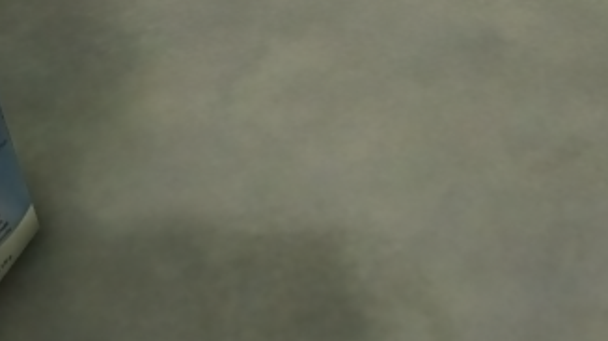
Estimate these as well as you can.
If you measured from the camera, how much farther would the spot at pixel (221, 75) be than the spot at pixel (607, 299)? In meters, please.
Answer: ~0.104 m
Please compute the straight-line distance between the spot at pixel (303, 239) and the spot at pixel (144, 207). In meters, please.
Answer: ~0.062 m
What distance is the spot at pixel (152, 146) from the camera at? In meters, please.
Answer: ~0.448 m
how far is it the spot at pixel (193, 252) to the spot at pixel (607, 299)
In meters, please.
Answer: ~0.148 m
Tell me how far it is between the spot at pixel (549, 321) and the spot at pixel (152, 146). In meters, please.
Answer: ~0.173 m
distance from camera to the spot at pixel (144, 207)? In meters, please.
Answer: ~0.423 m
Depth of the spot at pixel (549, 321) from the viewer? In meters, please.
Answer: ~0.370 m
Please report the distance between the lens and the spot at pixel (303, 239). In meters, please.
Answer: ~0.406 m
